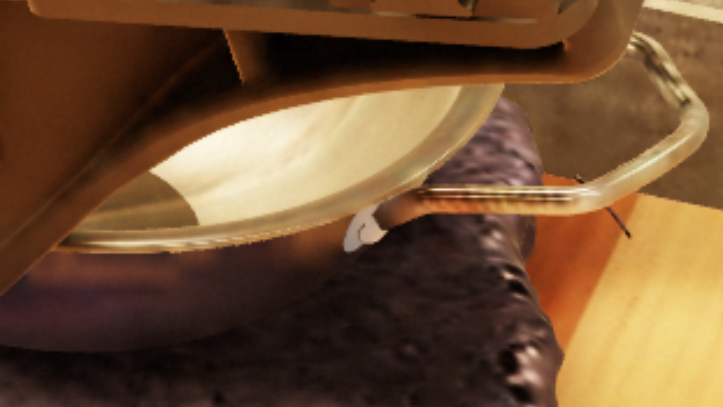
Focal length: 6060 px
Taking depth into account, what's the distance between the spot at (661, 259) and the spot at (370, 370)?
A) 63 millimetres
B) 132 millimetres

A) 63 millimetres

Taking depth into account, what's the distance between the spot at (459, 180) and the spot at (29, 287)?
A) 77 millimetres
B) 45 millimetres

A) 77 millimetres

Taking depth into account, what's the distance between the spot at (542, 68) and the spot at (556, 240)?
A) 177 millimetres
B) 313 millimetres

A) 177 millimetres

